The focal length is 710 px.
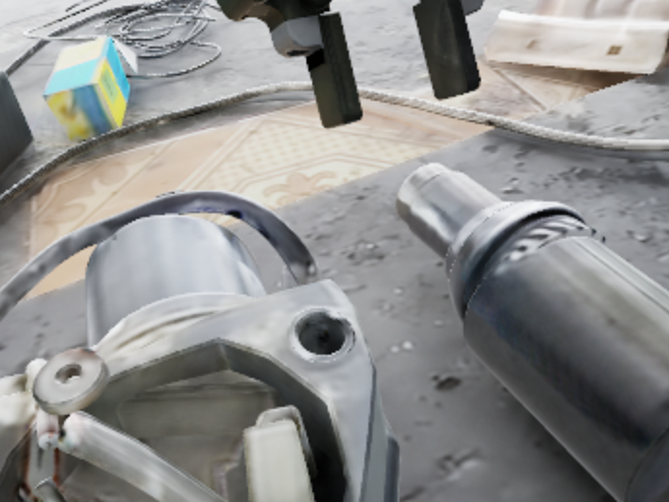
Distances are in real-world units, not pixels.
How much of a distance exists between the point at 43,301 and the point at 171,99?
20.2cm

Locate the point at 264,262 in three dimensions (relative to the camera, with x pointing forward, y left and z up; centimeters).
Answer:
(32.0, 3.2, -0.5)

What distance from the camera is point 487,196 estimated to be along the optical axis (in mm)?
270

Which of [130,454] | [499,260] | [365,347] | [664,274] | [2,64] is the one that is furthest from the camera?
[2,64]

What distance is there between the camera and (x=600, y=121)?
380 millimetres

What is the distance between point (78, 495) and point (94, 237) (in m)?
0.096

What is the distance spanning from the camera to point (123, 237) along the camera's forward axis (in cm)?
23.8

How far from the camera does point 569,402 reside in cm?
20.5

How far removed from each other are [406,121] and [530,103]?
71 mm

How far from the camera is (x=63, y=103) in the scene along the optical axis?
0.419 m

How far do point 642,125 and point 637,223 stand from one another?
81mm

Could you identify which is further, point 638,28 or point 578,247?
point 638,28

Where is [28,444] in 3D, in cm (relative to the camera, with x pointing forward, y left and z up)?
(15.8, 7.0, -4.4)

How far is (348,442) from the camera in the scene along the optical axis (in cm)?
14.2

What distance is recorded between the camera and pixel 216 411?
0.568ft

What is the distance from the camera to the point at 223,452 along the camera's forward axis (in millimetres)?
173

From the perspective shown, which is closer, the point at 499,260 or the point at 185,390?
the point at 185,390
